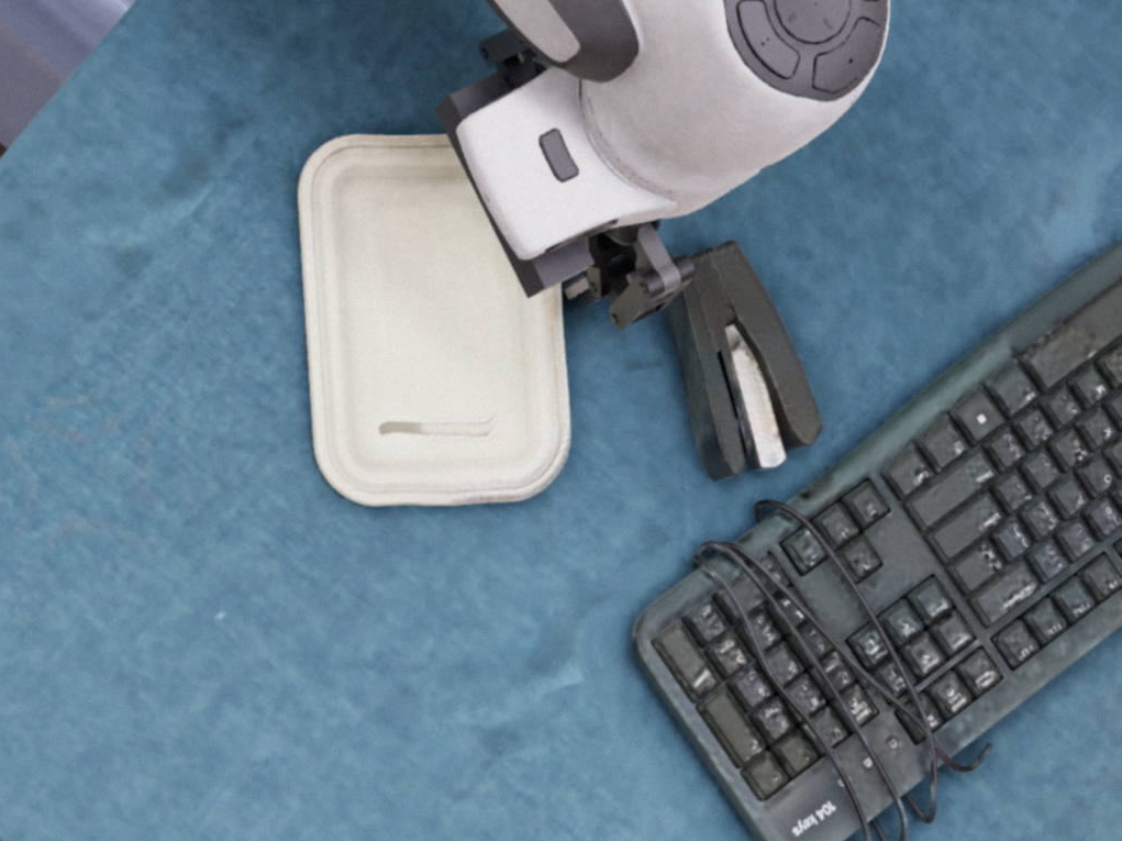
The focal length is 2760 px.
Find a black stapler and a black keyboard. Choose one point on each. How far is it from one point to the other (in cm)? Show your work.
Black stapler: pixel (743, 338), depth ≈ 133.6 cm
Black keyboard: pixel (864, 594), depth ≈ 135.0 cm
Gap across the image ≈ 13.8 cm
Depth gap = 135.0 - 133.6 = 1.4 cm
Distance = √(gap across the image² + depth gap²) = √(13.8² + 1.4²) = 13.9 cm
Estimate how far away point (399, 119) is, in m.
1.321
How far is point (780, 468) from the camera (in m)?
1.361
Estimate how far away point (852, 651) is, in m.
1.353
